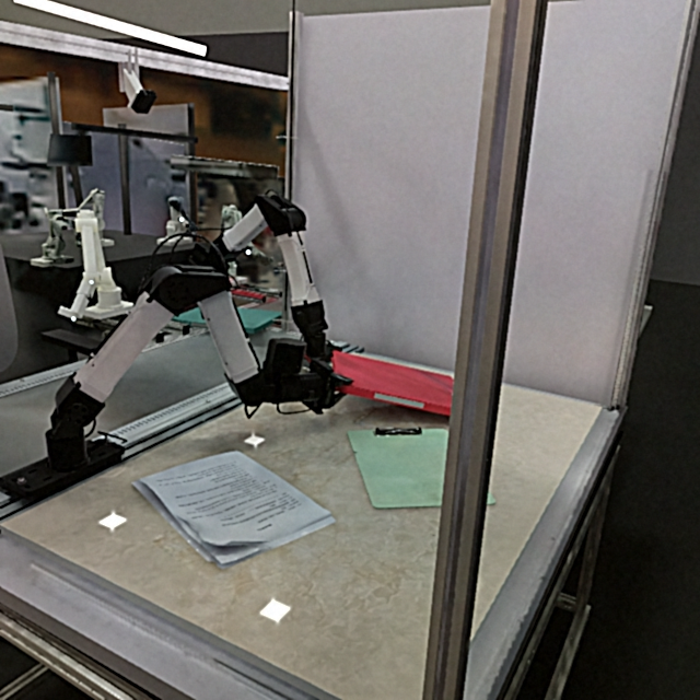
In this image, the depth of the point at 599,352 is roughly 163.2 cm.
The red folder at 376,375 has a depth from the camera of 150.5 cm.
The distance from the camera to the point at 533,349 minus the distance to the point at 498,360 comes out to 122.0 cm.
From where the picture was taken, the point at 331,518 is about 105.4 cm away.
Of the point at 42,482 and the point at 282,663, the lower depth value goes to the point at 282,663.
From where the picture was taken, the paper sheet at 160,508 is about 106.2 cm away.
